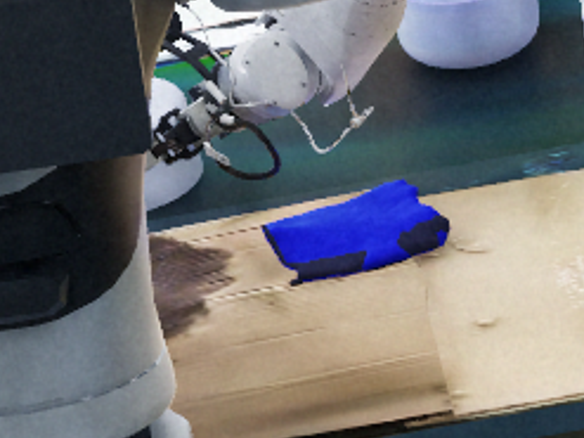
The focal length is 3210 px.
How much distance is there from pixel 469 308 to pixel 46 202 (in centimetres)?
61.5

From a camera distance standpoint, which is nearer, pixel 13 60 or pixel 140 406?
pixel 13 60

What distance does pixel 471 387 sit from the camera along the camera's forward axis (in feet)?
9.261

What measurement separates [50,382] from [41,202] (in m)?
0.147

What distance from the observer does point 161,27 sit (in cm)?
244.6

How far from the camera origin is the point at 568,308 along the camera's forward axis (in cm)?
289.7

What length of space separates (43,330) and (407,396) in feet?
1.511

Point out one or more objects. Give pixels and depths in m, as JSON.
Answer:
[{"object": "blue cloth", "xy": [351, 228], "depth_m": 3.033}]

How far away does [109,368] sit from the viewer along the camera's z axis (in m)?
2.491

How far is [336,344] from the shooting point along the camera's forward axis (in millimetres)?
2898

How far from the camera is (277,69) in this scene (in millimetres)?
2984

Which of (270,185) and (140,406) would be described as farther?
(270,185)

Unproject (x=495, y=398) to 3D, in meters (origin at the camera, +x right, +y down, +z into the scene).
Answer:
(0.178, 0.157, 2.804)

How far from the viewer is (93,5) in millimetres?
2295

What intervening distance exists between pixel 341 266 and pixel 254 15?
2.069 feet

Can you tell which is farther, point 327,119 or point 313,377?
point 327,119

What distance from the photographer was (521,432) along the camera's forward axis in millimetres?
2799

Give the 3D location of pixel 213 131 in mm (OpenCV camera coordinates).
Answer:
(-76, -85, 3102)
